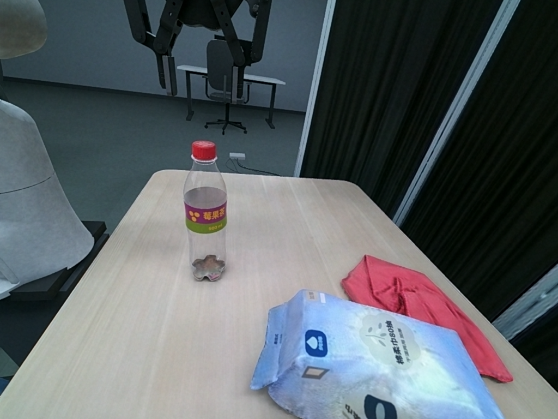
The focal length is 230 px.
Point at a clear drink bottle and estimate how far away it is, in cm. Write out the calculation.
Location: (202, 221)
Opposite edges: (185, 217), (227, 217)
Apparent size = 227 - 185 = 42 px
Real size: about 6.0 cm
Depth = focal length * real size / apparent size = 230 * 6.0 / 42 = 32.9 cm
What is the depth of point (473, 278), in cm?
74.5
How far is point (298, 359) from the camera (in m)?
0.244
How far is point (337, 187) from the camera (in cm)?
81.8
